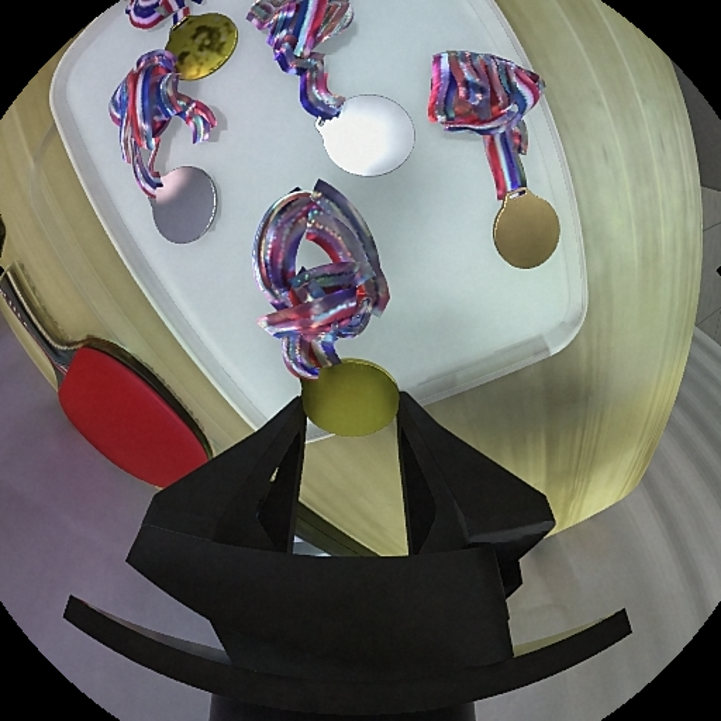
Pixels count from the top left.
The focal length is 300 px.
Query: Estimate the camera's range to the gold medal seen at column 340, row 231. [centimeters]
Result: 7.2 centimeters
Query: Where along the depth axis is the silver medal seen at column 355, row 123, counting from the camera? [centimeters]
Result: 9.8 centimeters
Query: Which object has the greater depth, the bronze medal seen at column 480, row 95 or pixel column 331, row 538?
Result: pixel column 331, row 538
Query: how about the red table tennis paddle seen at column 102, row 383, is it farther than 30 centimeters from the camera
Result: no
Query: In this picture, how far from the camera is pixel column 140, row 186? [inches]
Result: 4.1 inches
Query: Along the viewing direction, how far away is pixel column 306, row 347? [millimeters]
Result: 94 millimeters
